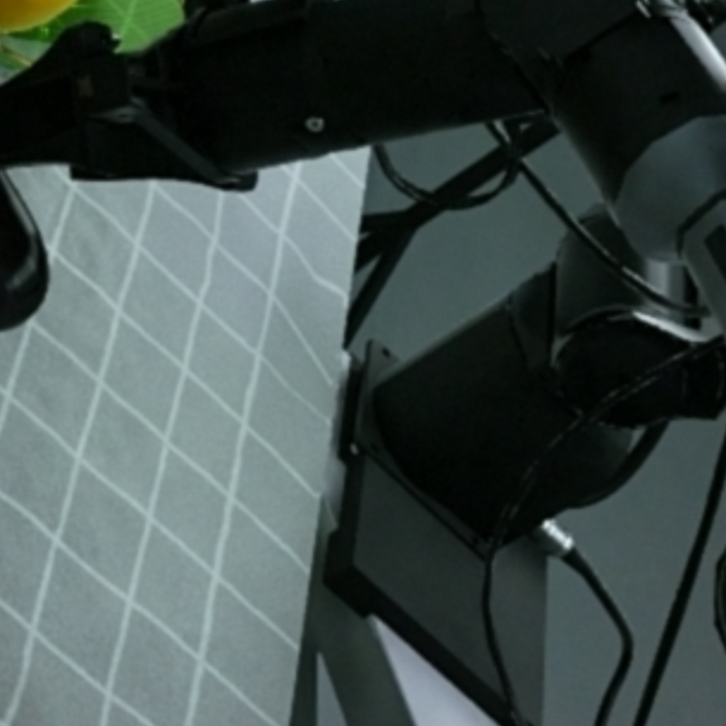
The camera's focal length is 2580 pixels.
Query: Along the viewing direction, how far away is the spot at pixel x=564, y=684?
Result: ~2.843 m
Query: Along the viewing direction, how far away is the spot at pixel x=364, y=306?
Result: ~2.138 m
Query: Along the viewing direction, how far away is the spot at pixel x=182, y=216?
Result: ~1.155 m
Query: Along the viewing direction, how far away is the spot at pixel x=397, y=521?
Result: ~1.157 m
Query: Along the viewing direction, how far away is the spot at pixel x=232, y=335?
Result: ~1.136 m
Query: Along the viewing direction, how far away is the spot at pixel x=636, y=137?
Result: ~0.808 m
